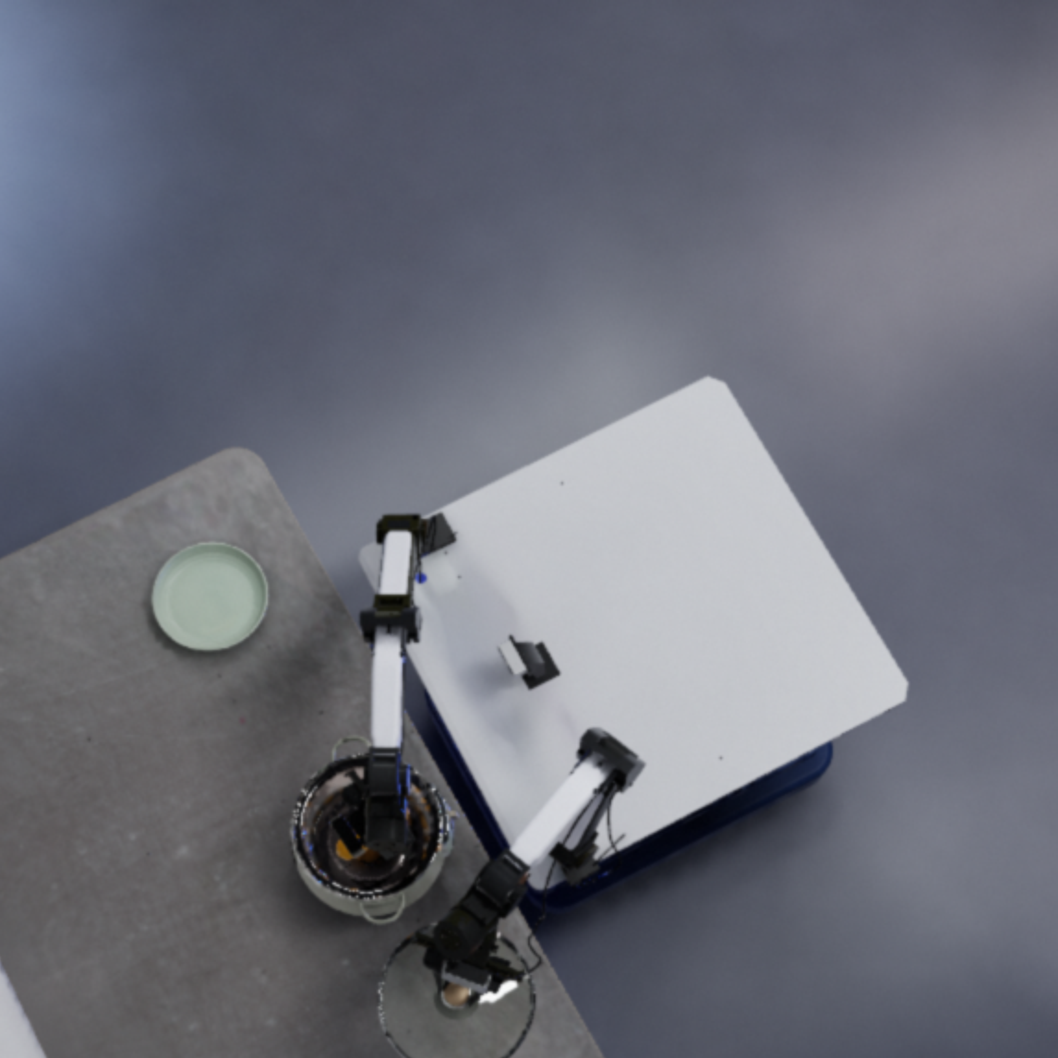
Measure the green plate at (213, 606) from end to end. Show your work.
True span ≈ 19.6 cm
Edge pixels: (151, 596), (267, 596)
Span in pixels = 267 - 151 = 116 px
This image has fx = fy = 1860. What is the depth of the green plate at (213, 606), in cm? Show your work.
Depth = focal length · true span / span in pixels = 1860 · 19.6 / 116 = 314.3 cm
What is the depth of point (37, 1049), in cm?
292.6
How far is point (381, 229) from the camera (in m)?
4.240
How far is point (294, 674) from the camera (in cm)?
312.9
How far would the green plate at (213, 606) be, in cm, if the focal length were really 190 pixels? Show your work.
Depth = focal length · true span / span in pixels = 190 · 19.6 / 116 = 32.1 cm
